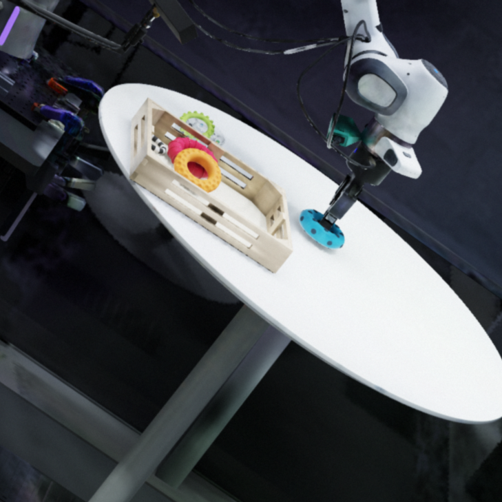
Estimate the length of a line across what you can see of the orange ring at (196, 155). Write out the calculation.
Physical span ~ 8.7 cm
Opposite edges: (178, 153), (220, 181)
Apparent span = sqrt((220 - 178)**2 + (181 - 153)**2) = 50 px
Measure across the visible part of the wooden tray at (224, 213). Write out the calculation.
Physical span ~ 33.8 cm
Opposite edges: (130, 132), (291, 241)
Apparent span = sqrt((291 - 130)**2 + (241 - 132)**2) = 194 px
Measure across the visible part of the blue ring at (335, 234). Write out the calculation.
Physical span ~ 9.8 cm
Opposite edges: (300, 212), (342, 246)
Apparent span = sqrt((342 - 300)**2 + (246 - 212)**2) = 54 px
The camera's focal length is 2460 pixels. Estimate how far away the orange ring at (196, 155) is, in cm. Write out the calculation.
Distance = focal length * physical span / apparent span = 2460 * 8.7 / 50 = 428.0 cm
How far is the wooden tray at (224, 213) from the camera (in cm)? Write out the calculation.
Distance = focal length * physical span / apparent span = 2460 * 33.8 / 194 = 428.6 cm
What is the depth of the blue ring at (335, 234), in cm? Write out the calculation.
Distance = focal length * physical span / apparent span = 2460 * 9.8 / 54 = 446.4 cm
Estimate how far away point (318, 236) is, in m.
4.42
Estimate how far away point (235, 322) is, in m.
4.45
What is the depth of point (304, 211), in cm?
445.0
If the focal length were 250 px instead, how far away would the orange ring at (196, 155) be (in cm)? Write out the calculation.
Distance = focal length * physical span / apparent span = 250 * 8.7 / 50 = 43.5 cm
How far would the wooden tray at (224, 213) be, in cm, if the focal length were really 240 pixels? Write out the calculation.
Distance = focal length * physical span / apparent span = 240 * 33.8 / 194 = 41.8 cm
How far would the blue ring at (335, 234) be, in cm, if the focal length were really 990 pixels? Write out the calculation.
Distance = focal length * physical span / apparent span = 990 * 9.8 / 54 = 179.7 cm
